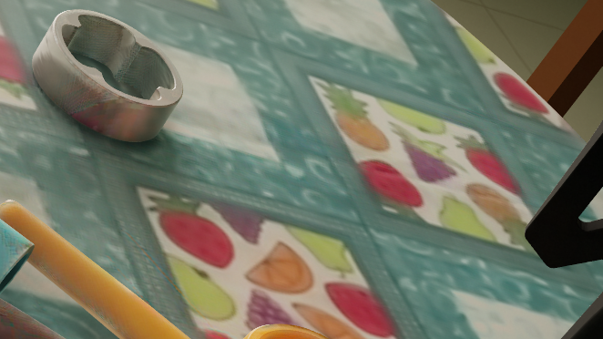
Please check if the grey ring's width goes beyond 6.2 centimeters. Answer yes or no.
No.
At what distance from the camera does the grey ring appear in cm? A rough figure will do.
About 73 centimeters.
